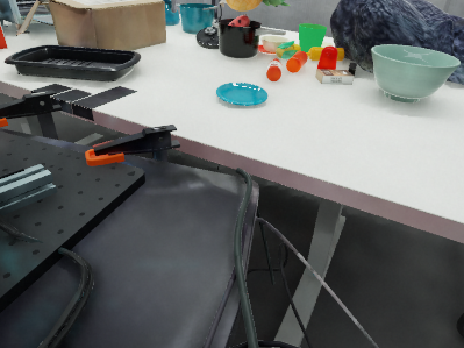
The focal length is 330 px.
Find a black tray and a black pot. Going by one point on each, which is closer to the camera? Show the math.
Black tray: at (104, 65), depth ≈ 74.4 cm
Black pot: at (245, 36), depth ≈ 83.8 cm
Depths: 74.4 < 83.8
Answer: black tray
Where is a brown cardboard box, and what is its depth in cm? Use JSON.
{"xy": [90, 27], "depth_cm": 76.9}
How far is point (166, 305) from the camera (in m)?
0.25
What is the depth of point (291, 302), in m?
0.43
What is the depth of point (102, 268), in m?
0.28
